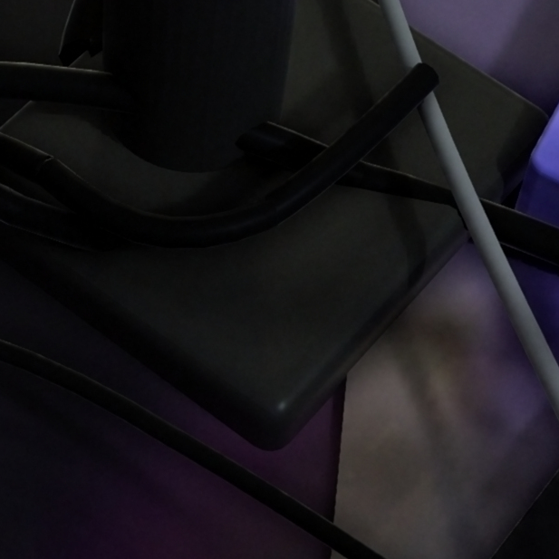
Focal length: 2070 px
Guess how far the spot at [193, 56] is from the lens. Report lengths in mm.
Answer:
Around 318 millimetres.
Is the spot at [234, 335] less than 700 millimetres out from the lens?
Answer:
yes
Find the depth of the spot at [535, 292]. Report lengths in mm.
Answer:
348 millimetres.
is the spot at [133, 385] further away than 200 millimetres from cam
Answer:
yes
Depth estimate for the spot at [464, 227], please. Report lengths in mm.
Answer:
That's 346 millimetres.
Estimate the camera's range to the spot at [476, 259]. Report lengths in mm.
Answer:
Roughly 350 millimetres.
